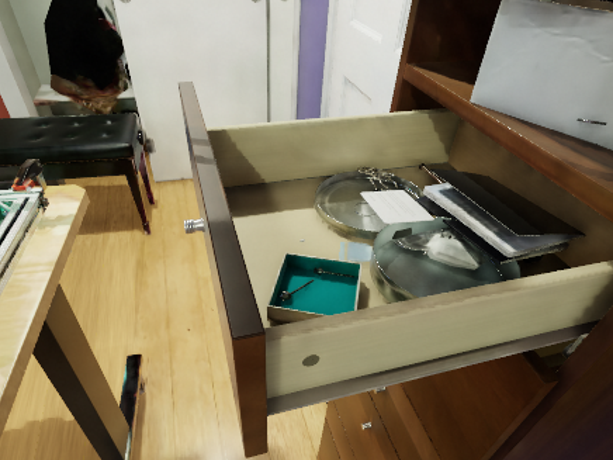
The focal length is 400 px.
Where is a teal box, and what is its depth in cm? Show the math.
Location: (342, 291)
Edge pixels: (274, 286), (358, 298)
Size in pixels = sqrt((358 - 274)^2 + (298 - 286)^2) = 85 px
Real size ≈ 7.4 cm
Distance = focal length * real size / size in pixels = 400 * 7.4 / 85 = 34.8 cm
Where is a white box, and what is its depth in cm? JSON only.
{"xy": [589, 40], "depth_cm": 28.8}
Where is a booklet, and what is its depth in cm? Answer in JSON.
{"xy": [525, 228], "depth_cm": 33.9}
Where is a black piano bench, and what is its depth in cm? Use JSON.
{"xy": [26, 137], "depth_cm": 167.1}
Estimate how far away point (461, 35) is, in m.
0.457
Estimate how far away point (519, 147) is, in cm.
32.5
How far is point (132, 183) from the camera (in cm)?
179.0
